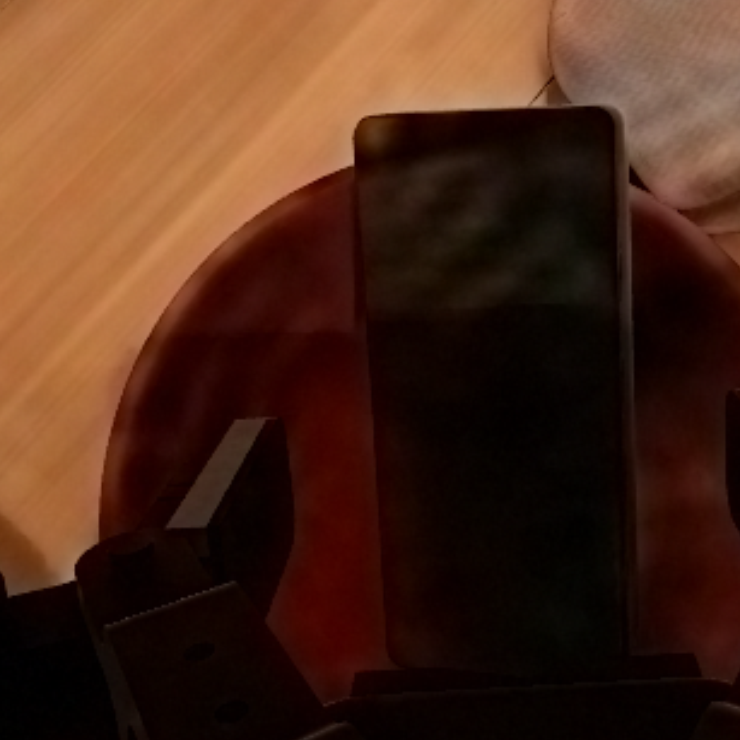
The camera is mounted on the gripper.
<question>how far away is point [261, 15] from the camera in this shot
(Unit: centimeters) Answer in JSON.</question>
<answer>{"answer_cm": 28.8}</answer>
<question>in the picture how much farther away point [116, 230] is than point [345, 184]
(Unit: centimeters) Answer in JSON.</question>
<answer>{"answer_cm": 6.9}</answer>
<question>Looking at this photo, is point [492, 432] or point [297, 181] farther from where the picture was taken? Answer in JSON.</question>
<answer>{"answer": "point [297, 181]"}</answer>
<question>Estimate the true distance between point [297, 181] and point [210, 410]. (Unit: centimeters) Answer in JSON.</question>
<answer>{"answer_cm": 8.1}</answer>
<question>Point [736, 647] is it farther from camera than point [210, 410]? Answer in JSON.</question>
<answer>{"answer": false}</answer>
